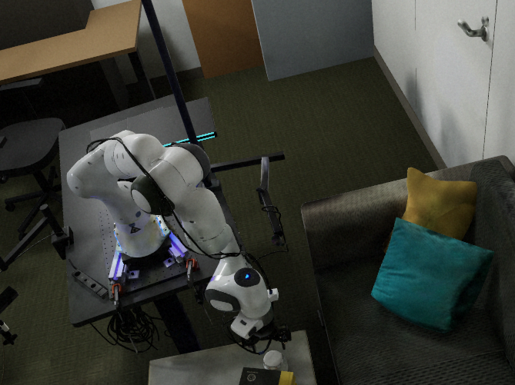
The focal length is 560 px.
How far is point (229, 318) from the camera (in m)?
2.59
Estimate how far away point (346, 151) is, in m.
3.29
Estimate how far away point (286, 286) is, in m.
2.66
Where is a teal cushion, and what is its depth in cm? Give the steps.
Position in the image: (426, 291)
Endpoints: (382, 262), (477, 296)
Size in the image = sqrt((477 - 382)^2 + (296 - 262)^2) = 101 px
Actual size ≈ 30.6 cm
Distance = focal length * actual size / size in the image = 560 * 30.6 / 101 = 169.7 cm
